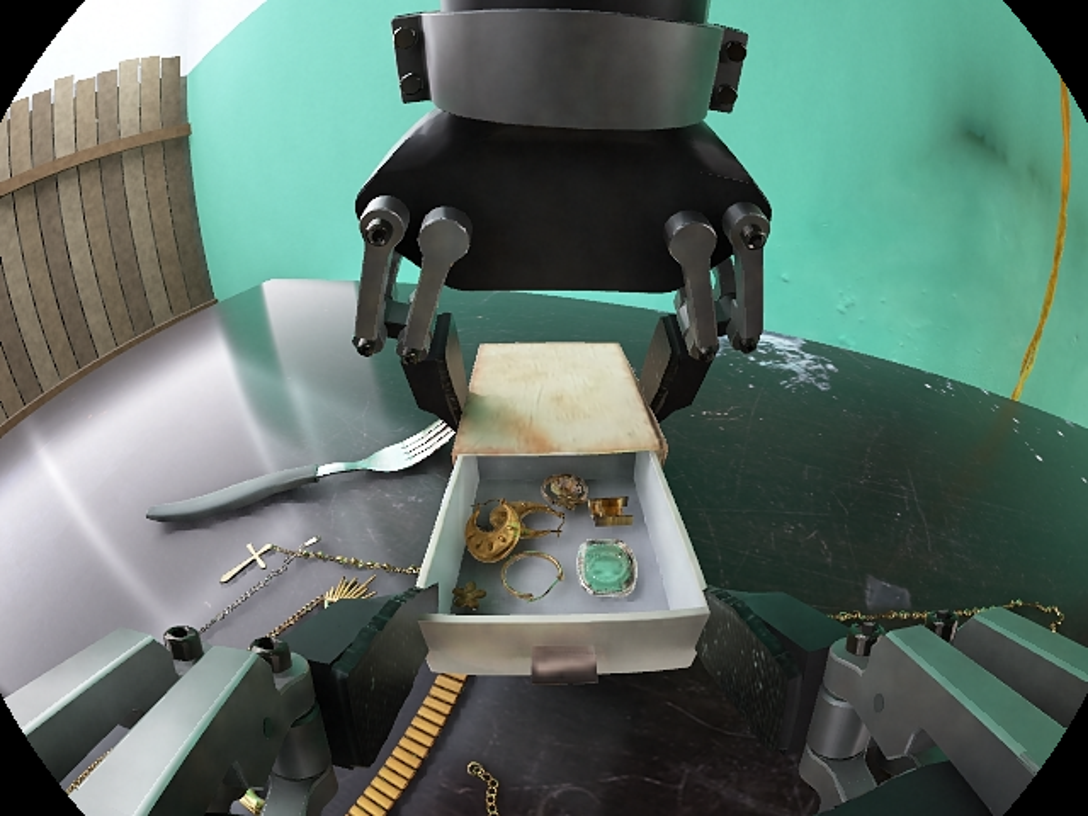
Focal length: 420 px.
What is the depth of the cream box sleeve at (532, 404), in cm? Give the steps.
Physical size ≈ 7.0 cm
Edge pixels: (464, 403), (649, 406)
Apparent size = √((649 - 464)² + (406 - 403)²) = 185 px
Distance = focal length · physical size / apparent size = 420 · 7.0 / 185 = 15.9 cm
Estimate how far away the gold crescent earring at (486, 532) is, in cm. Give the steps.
Physical size ≈ 1.8 cm
Edge pixels: (466, 538), (520, 522)
Apparent size = √((520 - 466)² + (538 - 522)²) = 56 px
Distance = focal length · physical size / apparent size = 420 · 1.8 / 56 = 13.5 cm
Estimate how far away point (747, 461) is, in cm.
20.6
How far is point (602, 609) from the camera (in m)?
0.106
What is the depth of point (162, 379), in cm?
29.6
